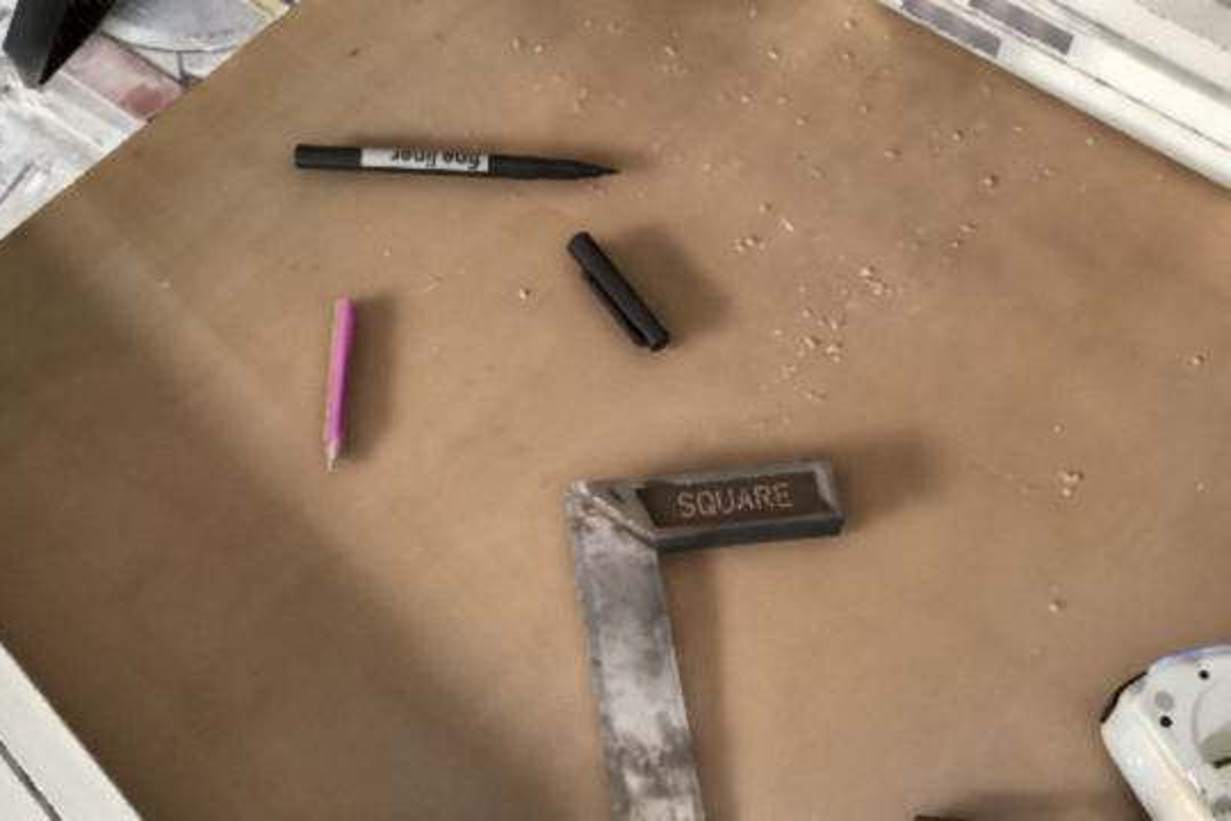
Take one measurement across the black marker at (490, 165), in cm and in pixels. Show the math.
True size ~ 14.0 cm
Opposite edges: (294, 156), (619, 172)
Size in pixels = sqrt((619 - 294)**2 + (172 - 156)**2) = 325 px
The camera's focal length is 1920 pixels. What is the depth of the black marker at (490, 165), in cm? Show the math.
Distance = focal length * true size / size in pixels = 1920 * 14.0 / 325 = 82.7 cm
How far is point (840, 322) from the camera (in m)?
0.794
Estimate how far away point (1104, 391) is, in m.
0.777
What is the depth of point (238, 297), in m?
0.798
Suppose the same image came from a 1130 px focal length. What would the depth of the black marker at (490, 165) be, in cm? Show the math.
Distance = focal length * true size / size in pixels = 1130 * 14.0 / 325 = 48.7 cm
